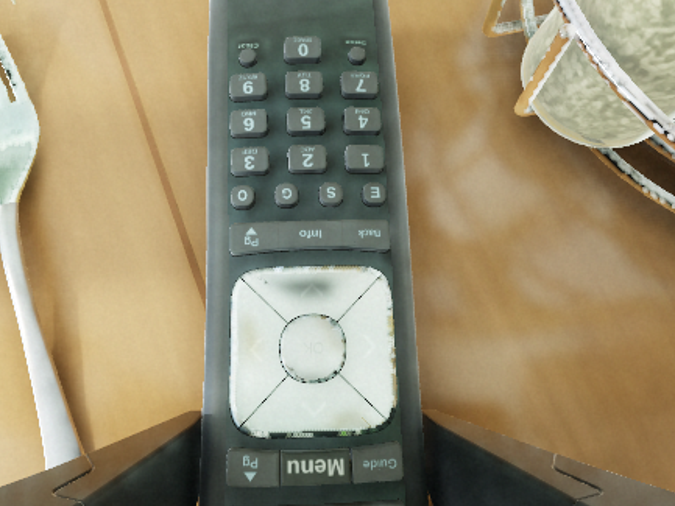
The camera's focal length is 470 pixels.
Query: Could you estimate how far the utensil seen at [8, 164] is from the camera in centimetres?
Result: 13.3
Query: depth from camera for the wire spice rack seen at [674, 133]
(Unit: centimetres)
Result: 10.3
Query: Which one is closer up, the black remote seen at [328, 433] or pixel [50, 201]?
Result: black remote seen at [328, 433]
